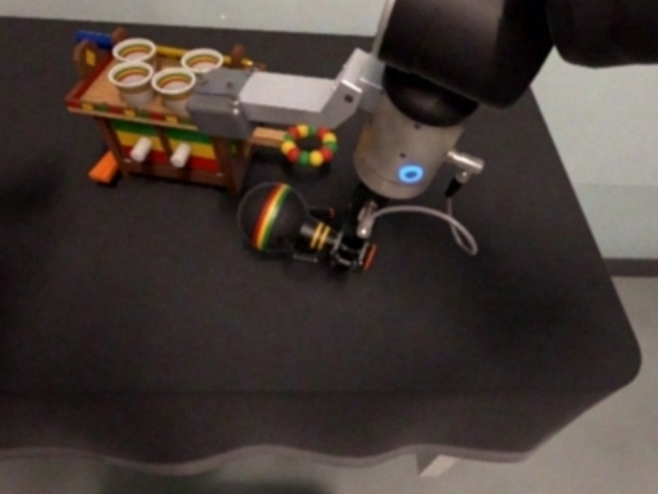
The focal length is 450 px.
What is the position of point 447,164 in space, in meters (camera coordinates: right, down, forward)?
(0.157, -0.107, 0.576)

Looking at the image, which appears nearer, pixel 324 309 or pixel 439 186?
pixel 324 309

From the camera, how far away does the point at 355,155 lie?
307mm

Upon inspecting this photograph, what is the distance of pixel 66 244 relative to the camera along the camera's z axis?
49.2 cm

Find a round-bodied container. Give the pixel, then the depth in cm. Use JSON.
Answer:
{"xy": [288, 224], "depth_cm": 41.5}

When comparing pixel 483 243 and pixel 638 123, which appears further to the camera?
pixel 638 123

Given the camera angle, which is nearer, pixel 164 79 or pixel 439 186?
pixel 164 79

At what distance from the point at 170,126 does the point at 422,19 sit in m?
0.33

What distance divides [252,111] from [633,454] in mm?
1265

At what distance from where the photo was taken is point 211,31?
2.458 ft

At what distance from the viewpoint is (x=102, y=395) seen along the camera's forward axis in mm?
406

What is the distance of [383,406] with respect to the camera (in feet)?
1.42

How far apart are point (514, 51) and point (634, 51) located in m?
0.05

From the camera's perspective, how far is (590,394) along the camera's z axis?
16.23 inches

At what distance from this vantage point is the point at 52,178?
1.800 ft

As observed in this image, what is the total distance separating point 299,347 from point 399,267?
0.14 meters

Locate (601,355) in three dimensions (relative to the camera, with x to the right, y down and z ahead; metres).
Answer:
(0.269, 0.107, 0.420)

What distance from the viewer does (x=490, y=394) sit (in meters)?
0.41
